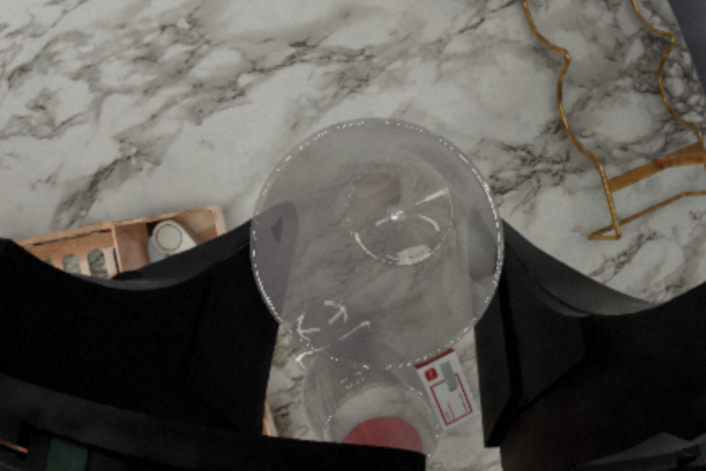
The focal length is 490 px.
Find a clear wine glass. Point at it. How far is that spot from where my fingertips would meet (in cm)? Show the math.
Where the fingertips would meet: pixel (385, 202), depth: about 14.4 cm
Clear wine glass: pixel (348, 257), depth: about 18.0 cm
Forward = object depth - fingertip depth = 18.0 - 14.4 = 3.6 cm
Right of the fingertips: about -1.6 cm
Down from the fingertips: about 2.2 cm
Total distance = sqrt(forward^2 + right^2 + down^2) = sqrt(3.6^2 + (-1.6)^2 + 2.2^2) = 4.5 cm
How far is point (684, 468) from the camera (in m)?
0.378
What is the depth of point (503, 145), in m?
0.440
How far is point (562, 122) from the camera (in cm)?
44.6
